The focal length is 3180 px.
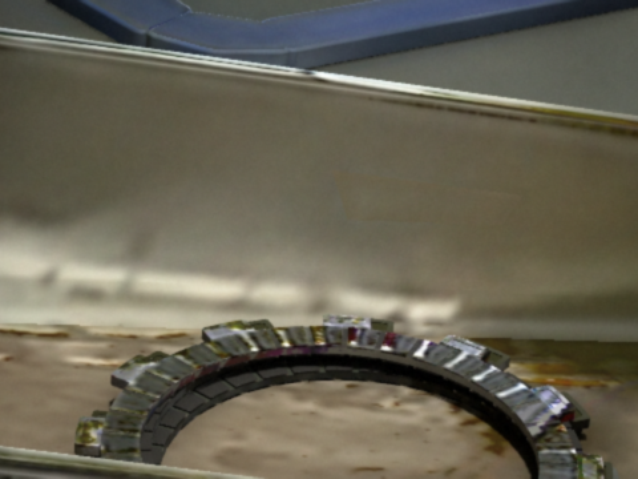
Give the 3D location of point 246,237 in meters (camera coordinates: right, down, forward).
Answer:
(-0.018, 0.000, 0.791)

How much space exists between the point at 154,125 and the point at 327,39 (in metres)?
0.156

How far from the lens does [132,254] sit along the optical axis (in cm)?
79.0

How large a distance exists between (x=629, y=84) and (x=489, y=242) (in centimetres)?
15.1

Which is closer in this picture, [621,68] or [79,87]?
[79,87]

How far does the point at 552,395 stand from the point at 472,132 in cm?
7.4

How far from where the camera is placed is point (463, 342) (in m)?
0.774

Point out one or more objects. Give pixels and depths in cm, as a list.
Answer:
- small grey clutch plate (104, 437): 72.7 cm

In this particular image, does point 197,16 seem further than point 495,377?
Yes

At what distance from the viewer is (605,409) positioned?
769 mm

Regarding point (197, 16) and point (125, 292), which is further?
point (197, 16)

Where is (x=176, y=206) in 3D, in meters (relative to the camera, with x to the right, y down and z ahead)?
(-0.035, -0.008, 0.787)

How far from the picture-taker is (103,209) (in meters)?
0.786

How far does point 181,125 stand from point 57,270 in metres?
0.048

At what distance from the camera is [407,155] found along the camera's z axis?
789 mm

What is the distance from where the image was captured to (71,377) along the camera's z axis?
76.6 cm

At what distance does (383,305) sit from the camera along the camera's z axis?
796mm

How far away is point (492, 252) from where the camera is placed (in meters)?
0.796
